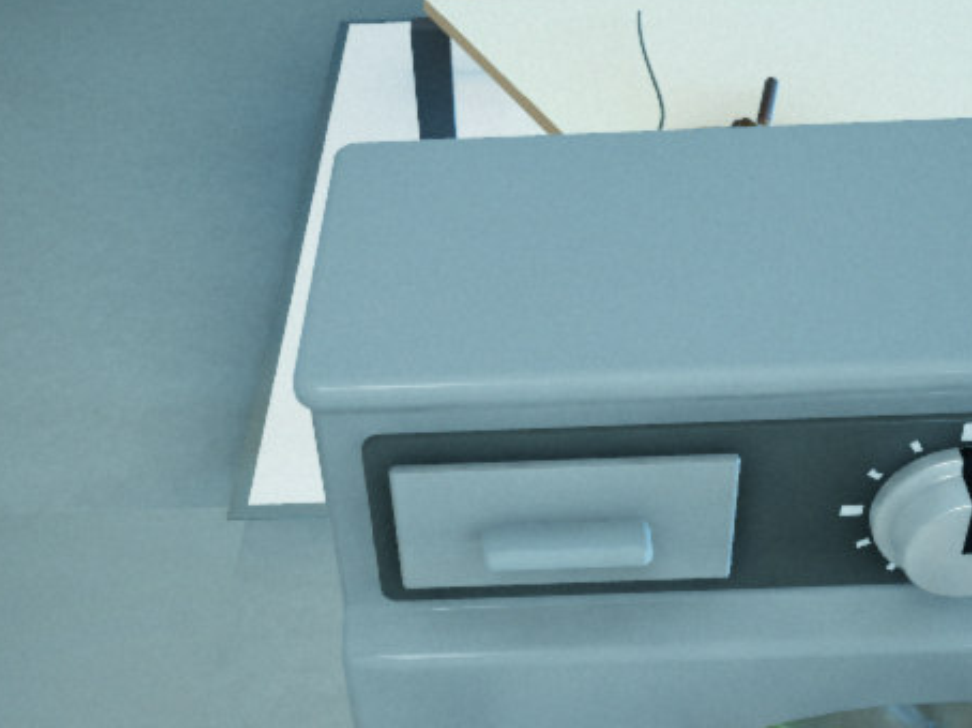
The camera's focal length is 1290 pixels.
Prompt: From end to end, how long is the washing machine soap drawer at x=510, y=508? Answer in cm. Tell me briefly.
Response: Estimated 10.1 centimetres.

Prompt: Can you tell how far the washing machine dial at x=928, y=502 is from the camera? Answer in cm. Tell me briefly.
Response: About 37.2 centimetres from the camera.

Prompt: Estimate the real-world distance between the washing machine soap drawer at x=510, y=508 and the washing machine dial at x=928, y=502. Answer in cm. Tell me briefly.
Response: 12.0 centimetres

